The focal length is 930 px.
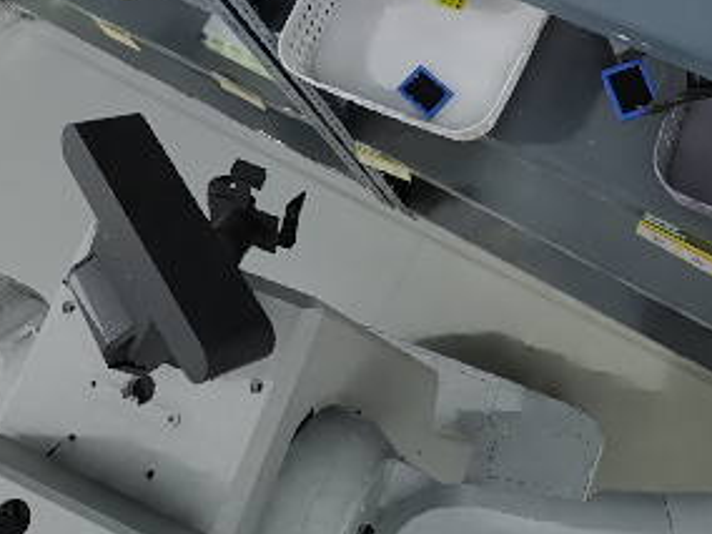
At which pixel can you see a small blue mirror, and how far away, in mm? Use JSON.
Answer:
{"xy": [638, 89], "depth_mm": 859}

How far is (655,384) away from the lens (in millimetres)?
1708

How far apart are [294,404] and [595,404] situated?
1232mm

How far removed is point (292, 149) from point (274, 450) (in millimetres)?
1377

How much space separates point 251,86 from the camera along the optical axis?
154.5 centimetres

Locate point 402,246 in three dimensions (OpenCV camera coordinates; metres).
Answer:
(0.095, -0.042, 1.895)

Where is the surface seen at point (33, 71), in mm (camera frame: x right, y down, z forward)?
(-771, -470, 2236)

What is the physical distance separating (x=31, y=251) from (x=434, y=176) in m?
1.107

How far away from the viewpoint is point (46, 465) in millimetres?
592

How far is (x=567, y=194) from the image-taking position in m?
1.356

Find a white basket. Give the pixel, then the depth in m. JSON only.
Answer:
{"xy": [357, 41], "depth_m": 1.065}

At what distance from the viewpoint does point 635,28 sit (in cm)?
58.5

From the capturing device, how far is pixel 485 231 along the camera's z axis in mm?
1777

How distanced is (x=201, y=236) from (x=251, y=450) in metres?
0.145

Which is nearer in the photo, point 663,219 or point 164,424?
point 164,424

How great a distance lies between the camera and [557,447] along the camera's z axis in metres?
1.493

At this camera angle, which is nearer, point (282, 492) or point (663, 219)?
point (282, 492)

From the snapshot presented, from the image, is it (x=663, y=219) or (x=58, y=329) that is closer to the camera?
(x=58, y=329)

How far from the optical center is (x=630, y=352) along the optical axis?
1732 mm
